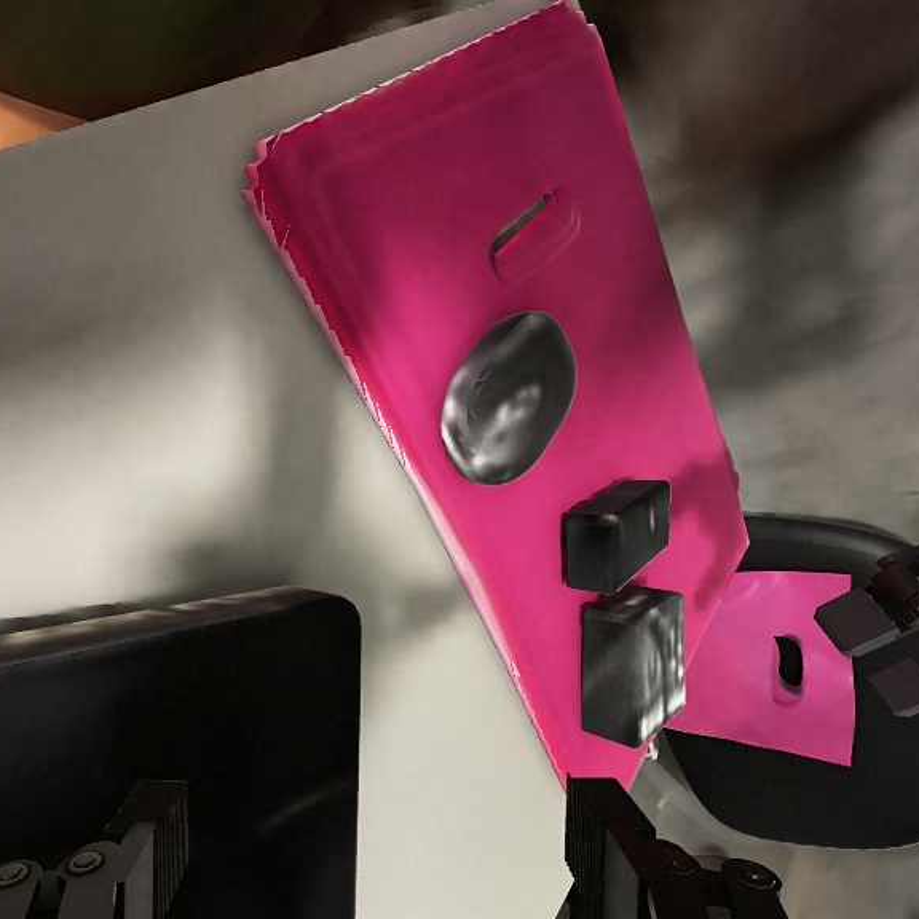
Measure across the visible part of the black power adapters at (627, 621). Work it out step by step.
Actual size: about 13.0 cm
Endpoints: (614, 486), (640, 746)
Apparent size = sqrt((640 - 614)^2 + (746 - 486)^2) = 261 px
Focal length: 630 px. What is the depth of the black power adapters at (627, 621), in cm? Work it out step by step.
Distance from the camera = focal length * actual size / apparent size = 630 * 13.0 / 261 = 31.4 cm
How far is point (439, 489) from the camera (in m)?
0.274
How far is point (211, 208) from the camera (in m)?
0.216
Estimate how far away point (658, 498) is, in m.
0.331
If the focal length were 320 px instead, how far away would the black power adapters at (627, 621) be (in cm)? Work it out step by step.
Distance from the camera = focal length * actual size / apparent size = 320 * 13.0 / 261 = 15.9 cm
